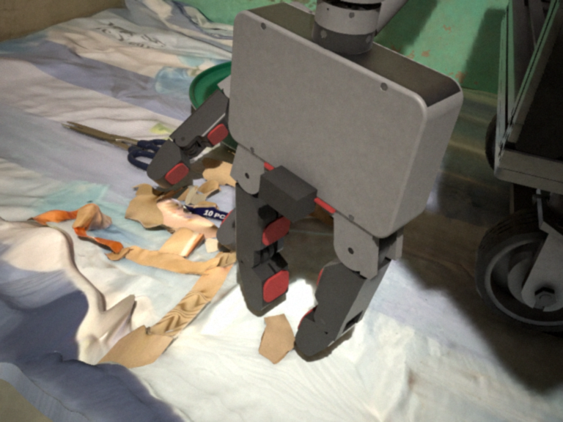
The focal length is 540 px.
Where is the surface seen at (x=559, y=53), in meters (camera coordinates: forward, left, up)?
(0.375, -0.193, 0.110)

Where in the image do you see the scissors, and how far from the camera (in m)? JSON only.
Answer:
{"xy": [152, 145], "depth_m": 0.859}

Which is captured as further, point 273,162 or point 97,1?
point 97,1

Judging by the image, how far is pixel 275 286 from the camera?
548 mm

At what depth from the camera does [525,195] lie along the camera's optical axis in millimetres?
825

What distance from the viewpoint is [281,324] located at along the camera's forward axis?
576 millimetres

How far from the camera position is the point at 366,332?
589 mm

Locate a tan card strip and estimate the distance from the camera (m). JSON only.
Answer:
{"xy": [136, 256], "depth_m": 0.658}

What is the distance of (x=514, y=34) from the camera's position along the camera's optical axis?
0.613 metres

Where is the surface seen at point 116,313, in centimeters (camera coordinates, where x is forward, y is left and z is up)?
(55.0, 16.8, -10.5)

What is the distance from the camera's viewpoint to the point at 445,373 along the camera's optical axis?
1.822ft

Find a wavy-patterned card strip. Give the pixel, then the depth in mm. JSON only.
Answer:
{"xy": [152, 346], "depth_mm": 539}

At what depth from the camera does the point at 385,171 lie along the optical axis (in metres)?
0.357

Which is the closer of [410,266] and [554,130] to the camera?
[554,130]

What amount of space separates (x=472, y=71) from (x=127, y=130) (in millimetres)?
767

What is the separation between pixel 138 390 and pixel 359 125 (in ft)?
1.023

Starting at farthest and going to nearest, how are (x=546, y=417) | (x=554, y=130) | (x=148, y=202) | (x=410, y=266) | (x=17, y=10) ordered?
(x=17, y=10)
(x=148, y=202)
(x=410, y=266)
(x=546, y=417)
(x=554, y=130)

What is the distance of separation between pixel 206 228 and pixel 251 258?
201 millimetres

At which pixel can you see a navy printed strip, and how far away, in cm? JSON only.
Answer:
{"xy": [210, 211], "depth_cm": 73.4}

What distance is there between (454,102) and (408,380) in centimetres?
31.5

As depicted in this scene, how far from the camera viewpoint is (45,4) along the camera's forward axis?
128.3cm

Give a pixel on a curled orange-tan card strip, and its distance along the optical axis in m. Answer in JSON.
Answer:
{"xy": [92, 221], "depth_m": 0.657}

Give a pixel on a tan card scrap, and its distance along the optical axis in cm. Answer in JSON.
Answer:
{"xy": [177, 242], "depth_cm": 66.8}
